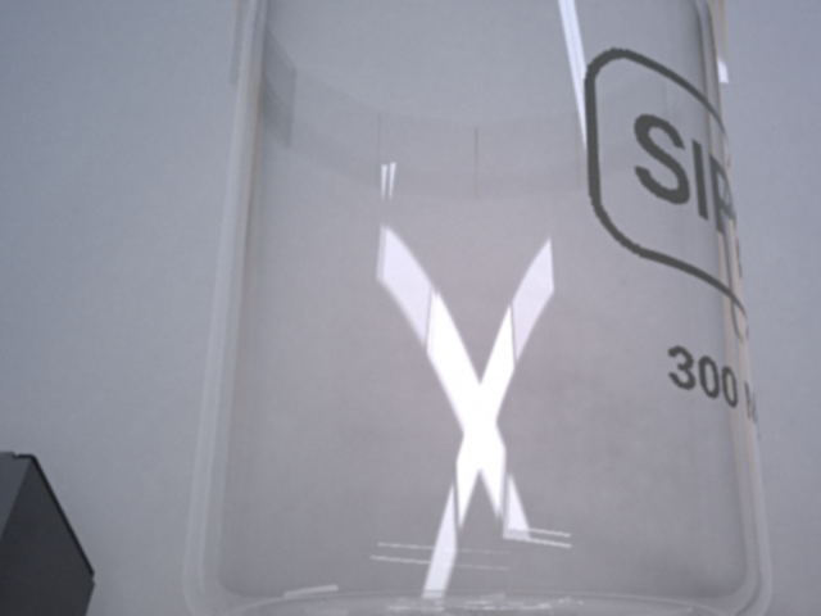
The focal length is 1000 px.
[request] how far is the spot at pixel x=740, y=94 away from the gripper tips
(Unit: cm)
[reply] Roughly 10 centimeters
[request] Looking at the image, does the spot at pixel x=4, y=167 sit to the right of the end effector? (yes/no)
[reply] No
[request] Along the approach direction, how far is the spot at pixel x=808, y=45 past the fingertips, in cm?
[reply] Roughly 9 centimeters
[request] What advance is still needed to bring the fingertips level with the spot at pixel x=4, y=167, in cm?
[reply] Roughly 7 centimeters
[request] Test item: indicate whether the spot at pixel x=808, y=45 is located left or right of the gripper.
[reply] Right
